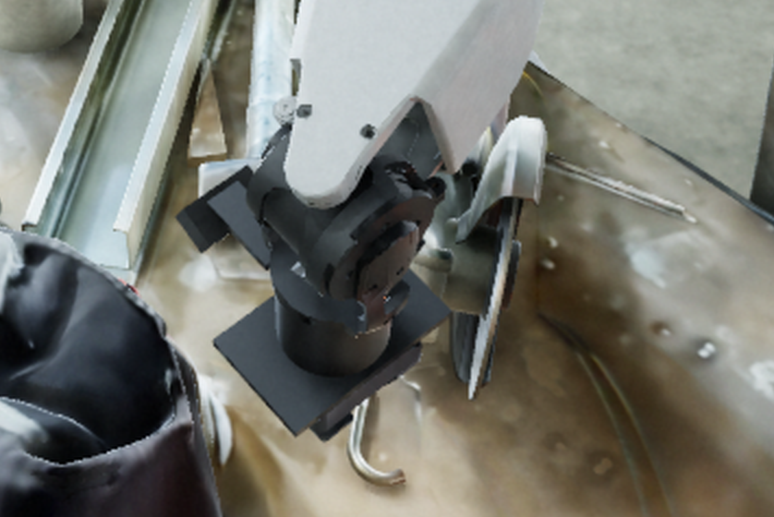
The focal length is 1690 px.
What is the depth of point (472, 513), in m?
1.018
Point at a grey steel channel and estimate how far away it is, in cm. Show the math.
Pixel: (83, 166)
Opposite edges: (102, 21), (202, 54)
Size in the image = √((202 − 102)² + (54 − 21)²) = 105 px
Actual size ≈ 7.6 cm
Distance from the camera = focal length × actual size ÷ size in the image = 1690 × 7.6 ÷ 105 = 122.3 cm
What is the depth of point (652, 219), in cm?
119.3
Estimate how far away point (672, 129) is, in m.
2.535
